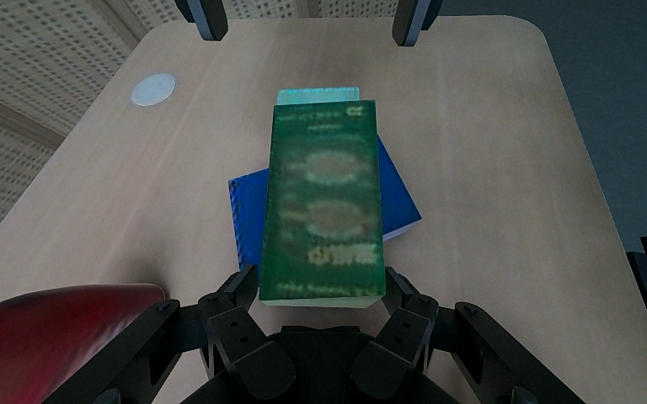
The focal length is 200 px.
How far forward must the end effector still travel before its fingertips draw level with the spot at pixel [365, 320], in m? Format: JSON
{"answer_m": 0.029}
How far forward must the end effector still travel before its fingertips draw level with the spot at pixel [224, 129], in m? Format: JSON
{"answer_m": 0.157}
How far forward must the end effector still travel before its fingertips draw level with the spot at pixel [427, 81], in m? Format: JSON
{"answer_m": 0.156}
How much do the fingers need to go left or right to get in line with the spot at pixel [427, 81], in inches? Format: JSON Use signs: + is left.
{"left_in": -6.1}
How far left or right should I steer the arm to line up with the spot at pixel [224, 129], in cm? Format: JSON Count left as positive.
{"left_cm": 13.2}
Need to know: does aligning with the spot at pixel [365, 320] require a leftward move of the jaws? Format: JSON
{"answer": false}
